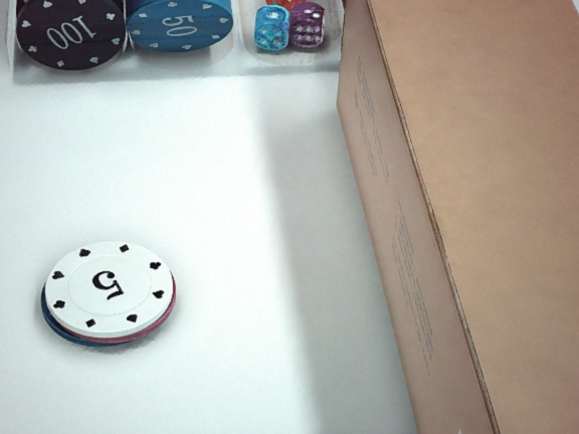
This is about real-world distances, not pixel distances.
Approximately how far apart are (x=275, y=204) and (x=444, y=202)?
10.7 centimetres

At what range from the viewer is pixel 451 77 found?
42.6cm

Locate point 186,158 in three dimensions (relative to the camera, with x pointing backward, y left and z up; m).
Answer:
(-0.500, 0.036, 0.020)

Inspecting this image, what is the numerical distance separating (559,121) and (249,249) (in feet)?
0.366

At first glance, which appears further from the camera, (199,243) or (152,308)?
(199,243)

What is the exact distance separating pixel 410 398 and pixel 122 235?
11.4 centimetres

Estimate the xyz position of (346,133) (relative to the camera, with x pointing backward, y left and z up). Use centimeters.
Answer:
(-50.3, -2.0, 2.9)

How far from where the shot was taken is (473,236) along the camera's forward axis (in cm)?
37.8

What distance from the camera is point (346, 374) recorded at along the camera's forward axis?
1.412 feet

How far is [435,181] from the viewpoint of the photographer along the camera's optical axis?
0.393m

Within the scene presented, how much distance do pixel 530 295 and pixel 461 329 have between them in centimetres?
2.1

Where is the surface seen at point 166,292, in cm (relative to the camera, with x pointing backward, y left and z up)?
(-43.9, 3.7, -2.3)

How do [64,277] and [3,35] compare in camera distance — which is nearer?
[64,277]

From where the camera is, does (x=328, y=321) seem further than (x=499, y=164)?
Yes

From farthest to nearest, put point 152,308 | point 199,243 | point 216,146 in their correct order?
point 216,146, point 199,243, point 152,308

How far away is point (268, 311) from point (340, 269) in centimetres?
2.9

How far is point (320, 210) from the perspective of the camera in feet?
1.582

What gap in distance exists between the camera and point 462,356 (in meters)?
0.356

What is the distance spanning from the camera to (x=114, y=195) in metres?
0.485

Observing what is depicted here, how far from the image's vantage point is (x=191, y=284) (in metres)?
0.456

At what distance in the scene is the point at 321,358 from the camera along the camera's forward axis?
1.426 ft

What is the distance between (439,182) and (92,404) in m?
0.120

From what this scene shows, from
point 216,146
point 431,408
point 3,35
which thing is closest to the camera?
point 431,408
